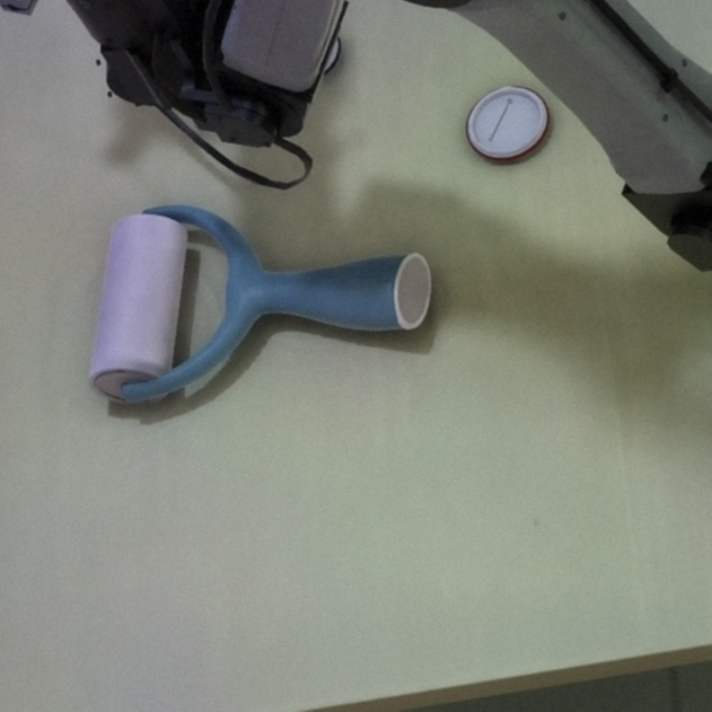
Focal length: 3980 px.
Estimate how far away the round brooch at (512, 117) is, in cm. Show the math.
True size ~ 5.0 cm
Edges: (477, 153), (537, 93)
Size in the image = sqrt((537 - 477)**2 + (153 - 93)**2) = 85 px
Distance from the camera = focal length * true size / size in the image = 3980 * 5.0 / 85 = 234.1 cm
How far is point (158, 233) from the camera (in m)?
2.338
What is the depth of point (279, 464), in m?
2.281
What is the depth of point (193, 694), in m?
2.228
